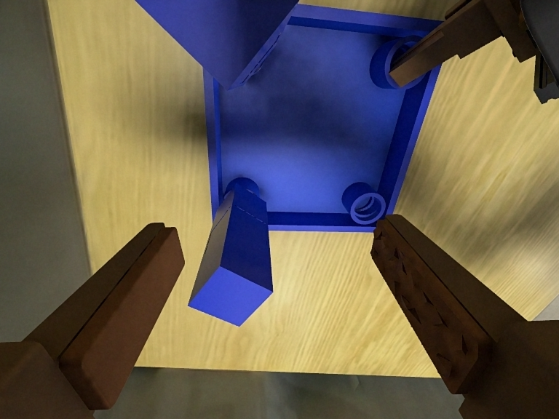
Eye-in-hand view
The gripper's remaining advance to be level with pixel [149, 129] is 15.4 cm.
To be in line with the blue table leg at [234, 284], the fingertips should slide 1.9 cm left.
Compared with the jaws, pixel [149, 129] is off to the left.
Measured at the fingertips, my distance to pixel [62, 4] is 22.0 cm.
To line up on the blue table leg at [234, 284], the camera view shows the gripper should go down.
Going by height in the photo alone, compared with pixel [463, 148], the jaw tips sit lower.
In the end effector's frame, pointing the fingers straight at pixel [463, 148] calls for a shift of 17.7 cm right and 1.3 cm down.
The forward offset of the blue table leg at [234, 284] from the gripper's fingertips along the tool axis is 3.1 cm.
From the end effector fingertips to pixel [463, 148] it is 24.6 cm.
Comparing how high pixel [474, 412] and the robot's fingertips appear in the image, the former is lower.
